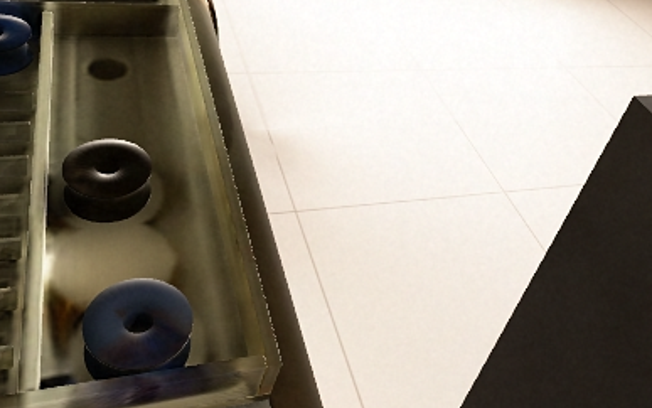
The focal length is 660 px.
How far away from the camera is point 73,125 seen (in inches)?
7.28

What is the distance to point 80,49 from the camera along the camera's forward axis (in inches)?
8.32

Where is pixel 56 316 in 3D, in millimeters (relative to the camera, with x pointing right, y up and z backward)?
(-56, -23, -142)

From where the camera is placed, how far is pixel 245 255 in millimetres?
147

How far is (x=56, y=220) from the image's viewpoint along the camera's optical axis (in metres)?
0.160

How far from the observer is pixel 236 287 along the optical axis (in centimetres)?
15.1

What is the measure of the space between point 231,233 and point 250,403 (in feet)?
0.122

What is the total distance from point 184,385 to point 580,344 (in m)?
0.240

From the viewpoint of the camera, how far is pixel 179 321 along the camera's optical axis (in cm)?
13.6

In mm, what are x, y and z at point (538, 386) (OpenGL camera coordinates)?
(108, -91, -349)

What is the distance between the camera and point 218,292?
0.504 feet

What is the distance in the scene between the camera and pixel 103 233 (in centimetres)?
16.0

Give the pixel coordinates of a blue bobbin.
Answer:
(0,51)

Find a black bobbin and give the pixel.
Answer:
(120,179)
